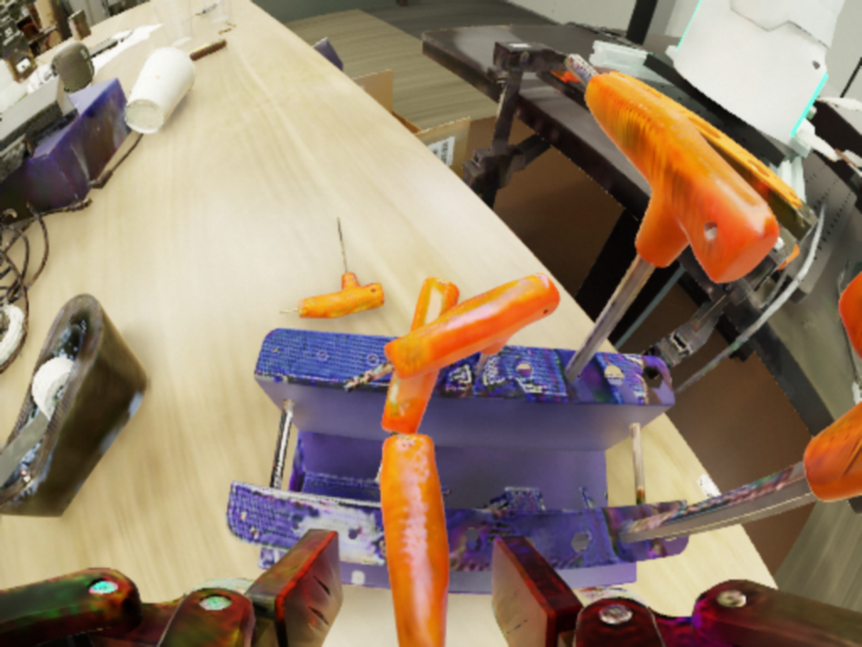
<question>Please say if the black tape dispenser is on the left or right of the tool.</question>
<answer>left</answer>
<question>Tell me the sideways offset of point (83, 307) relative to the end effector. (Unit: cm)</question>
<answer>21.2 left</answer>
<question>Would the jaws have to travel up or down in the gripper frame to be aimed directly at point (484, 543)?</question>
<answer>down</answer>
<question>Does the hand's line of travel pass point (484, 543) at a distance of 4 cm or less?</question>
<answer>yes</answer>
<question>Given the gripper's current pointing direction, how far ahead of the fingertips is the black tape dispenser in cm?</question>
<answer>9.5</answer>
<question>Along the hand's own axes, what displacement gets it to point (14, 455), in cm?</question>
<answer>25.7 left; 1.6 down; 6.1 forward</answer>
